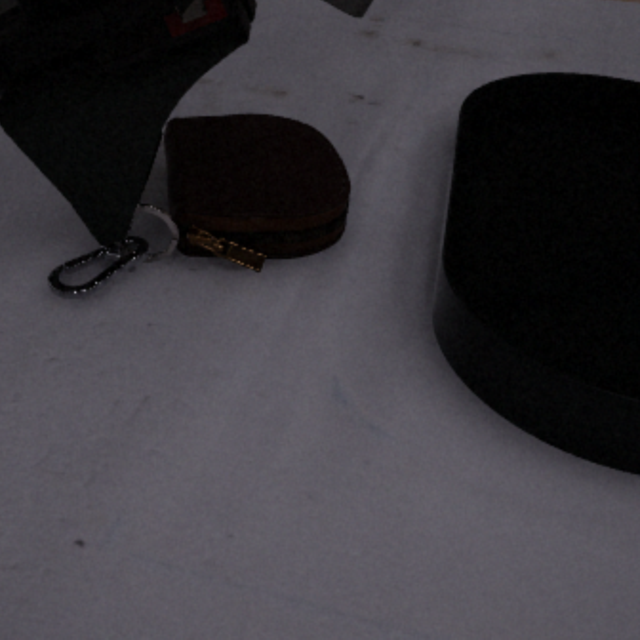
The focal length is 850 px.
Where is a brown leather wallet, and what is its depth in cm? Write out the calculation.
Pixel: (233, 174)
Endpoints: (168, 193), (350, 193)
Size in pixels = 350 - 168 = 182 px
Physical size ≈ 8.5 cm
Depth = focal length · physical size / size in pixels = 850 · 8.5 / 182 = 39.7 cm
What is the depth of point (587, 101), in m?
0.520
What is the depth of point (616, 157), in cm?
48.3
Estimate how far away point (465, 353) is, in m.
0.320
